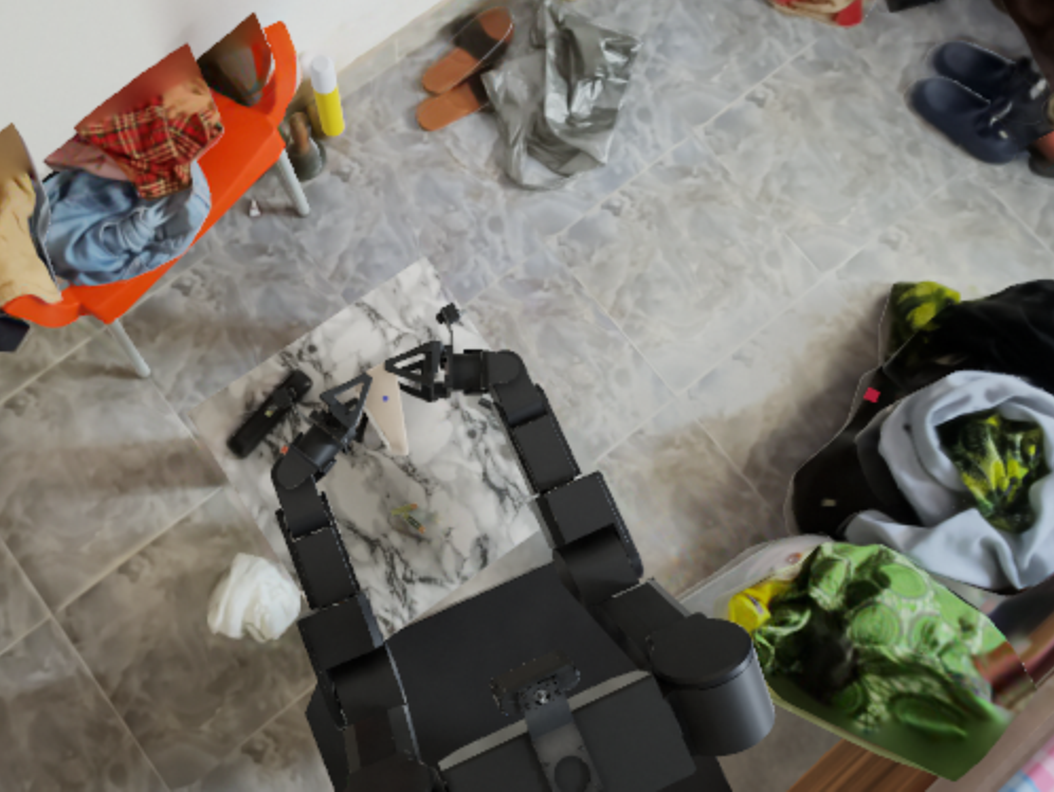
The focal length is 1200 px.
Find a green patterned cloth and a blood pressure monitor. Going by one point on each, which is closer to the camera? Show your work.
Green patterned cloth: pixel (824, 649), depth ~ 192.4 cm
Blood pressure monitor: pixel (384, 414), depth ~ 174.3 cm
Comparison: 174.3 < 192.4
Closer to the camera: blood pressure monitor
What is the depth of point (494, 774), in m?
1.319
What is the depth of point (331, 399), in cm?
173.1
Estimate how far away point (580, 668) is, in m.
2.036
